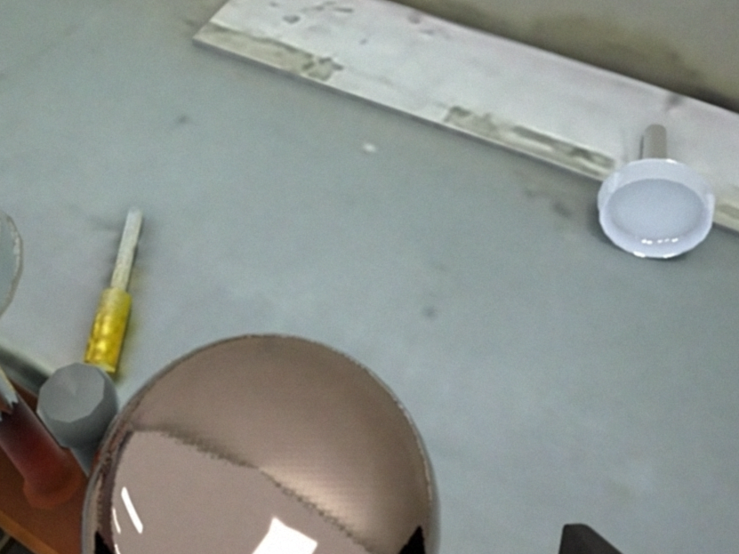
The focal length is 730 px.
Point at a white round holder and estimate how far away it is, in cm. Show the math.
Position in the image: (654, 224)
Opposite edges: (608, 236), (692, 169)
Apparent size = √((692 - 608)² + (236 - 169)²) = 107 px
Physical size ≈ 5.3 cm
Depth = focal length × physical size / apparent size = 730 × 5.3 / 107 = 36.2 cm
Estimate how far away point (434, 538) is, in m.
0.100
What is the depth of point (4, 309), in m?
0.167
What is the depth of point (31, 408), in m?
0.299
